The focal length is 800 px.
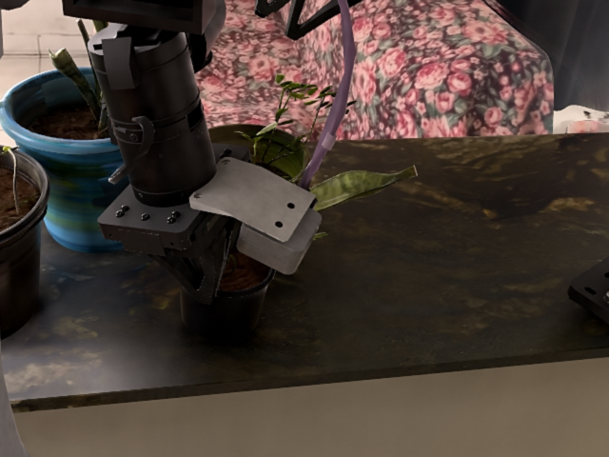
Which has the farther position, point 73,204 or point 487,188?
point 487,188

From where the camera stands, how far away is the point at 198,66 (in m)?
0.516

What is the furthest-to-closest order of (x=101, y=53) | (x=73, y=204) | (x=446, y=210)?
(x=446, y=210) → (x=73, y=204) → (x=101, y=53)

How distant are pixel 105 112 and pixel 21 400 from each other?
24.4 centimetres

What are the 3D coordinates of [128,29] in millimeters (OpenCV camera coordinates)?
(-99, -112, 448)

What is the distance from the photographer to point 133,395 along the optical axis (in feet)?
1.902

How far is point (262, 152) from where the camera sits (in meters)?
0.771

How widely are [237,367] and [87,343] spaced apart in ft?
0.388

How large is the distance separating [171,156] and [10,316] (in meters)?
0.212

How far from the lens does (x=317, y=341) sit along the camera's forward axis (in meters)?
0.637

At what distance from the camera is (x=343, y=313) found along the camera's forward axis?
66.6 centimetres

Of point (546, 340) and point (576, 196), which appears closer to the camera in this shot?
point (546, 340)

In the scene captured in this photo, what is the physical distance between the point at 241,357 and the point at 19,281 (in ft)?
0.575

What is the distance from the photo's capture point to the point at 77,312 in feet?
2.088

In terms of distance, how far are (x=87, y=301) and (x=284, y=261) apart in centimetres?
23.4

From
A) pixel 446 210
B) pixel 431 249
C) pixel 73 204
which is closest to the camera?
pixel 73 204

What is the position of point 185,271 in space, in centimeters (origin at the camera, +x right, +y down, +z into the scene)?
(-8.5, 3.1, 56.3)

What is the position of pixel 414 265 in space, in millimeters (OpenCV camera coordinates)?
(100, 33, 727)

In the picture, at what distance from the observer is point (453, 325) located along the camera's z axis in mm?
667

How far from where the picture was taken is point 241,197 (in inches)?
19.49

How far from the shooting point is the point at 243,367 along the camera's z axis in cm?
60.6

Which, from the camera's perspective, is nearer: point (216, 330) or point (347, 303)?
point (216, 330)

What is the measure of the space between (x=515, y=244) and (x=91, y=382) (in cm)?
41.6
